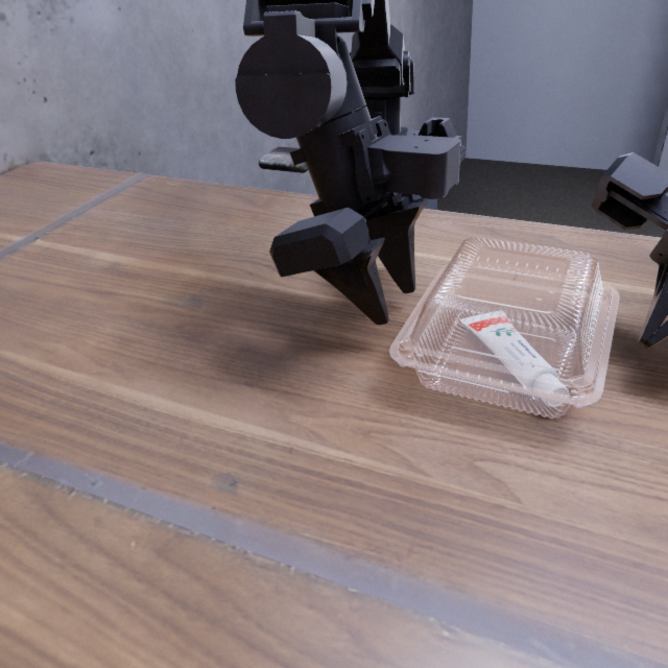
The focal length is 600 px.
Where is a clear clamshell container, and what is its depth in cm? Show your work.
Position in the image: (483, 312)
Endpoints: (414, 308), (611, 342)
Size in the image = √((611 − 414)² + (342 − 308)²) = 200 px
True size ≈ 13.9 cm
Depth = focal length × true size / size in the image = 600 × 13.9 / 200 = 41.7 cm
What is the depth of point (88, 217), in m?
0.75
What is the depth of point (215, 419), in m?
0.43
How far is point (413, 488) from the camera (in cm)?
37.1
